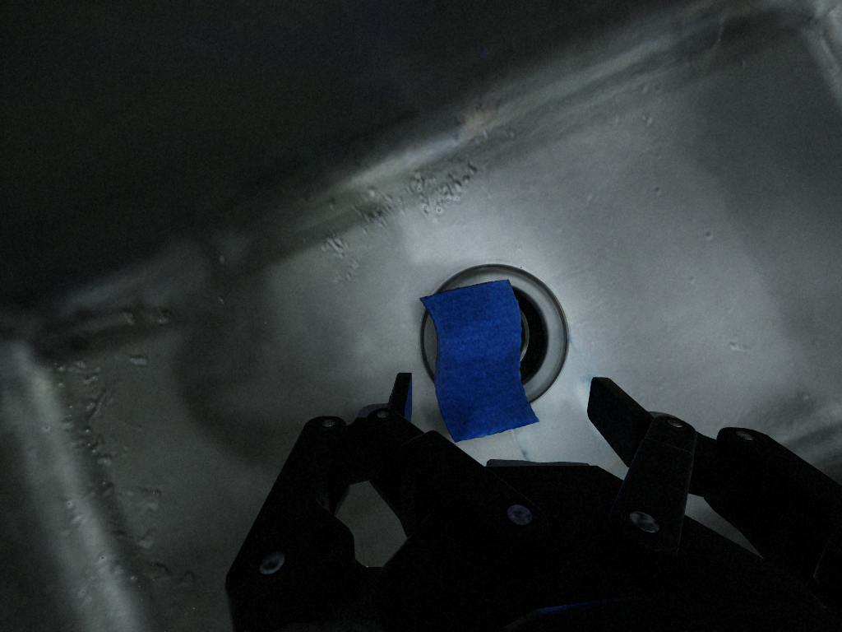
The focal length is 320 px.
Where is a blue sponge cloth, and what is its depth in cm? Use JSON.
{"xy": [475, 311], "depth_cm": 24.2}
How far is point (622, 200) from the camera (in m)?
0.254
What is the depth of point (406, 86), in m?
0.217
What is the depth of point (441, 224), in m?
0.257
